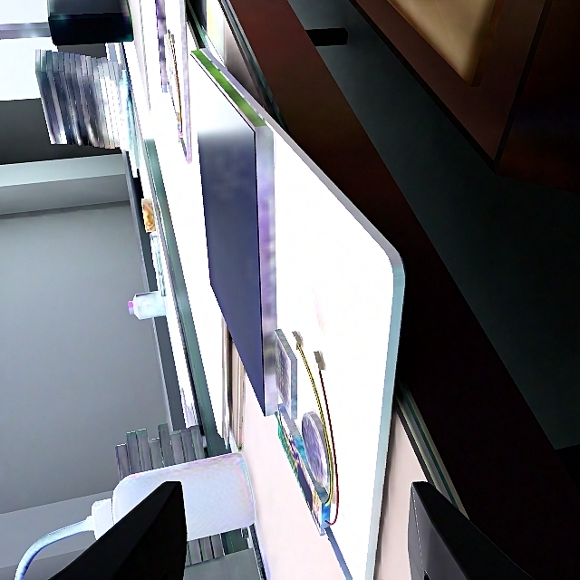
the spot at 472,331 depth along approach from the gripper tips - 88 millimeters
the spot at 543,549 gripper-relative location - 58 millimeters right, then 37 millimeters down, then 28 millimeters forward
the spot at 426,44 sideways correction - 66 millimeters right
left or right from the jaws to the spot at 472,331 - Right
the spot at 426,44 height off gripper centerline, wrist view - 64 millimeters up
